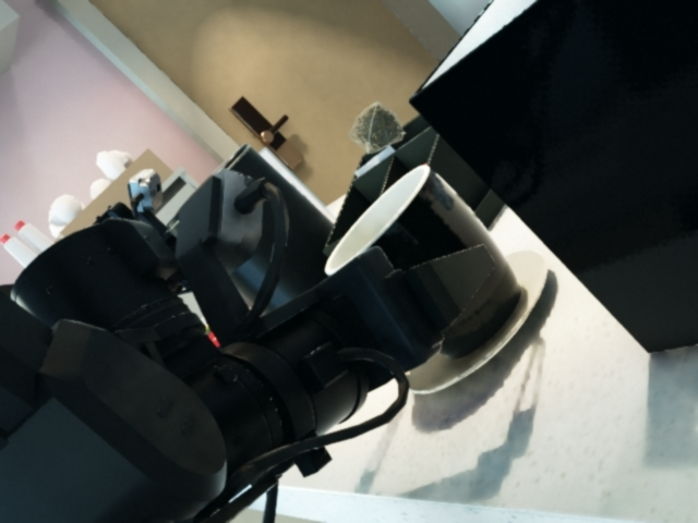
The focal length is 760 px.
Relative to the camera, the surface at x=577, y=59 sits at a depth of 24.4 cm.
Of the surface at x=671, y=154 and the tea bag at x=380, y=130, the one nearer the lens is the surface at x=671, y=154.
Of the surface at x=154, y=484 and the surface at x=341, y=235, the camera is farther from the surface at x=341, y=235.
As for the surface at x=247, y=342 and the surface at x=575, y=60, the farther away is the surface at x=247, y=342.
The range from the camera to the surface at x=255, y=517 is 150.4 cm.
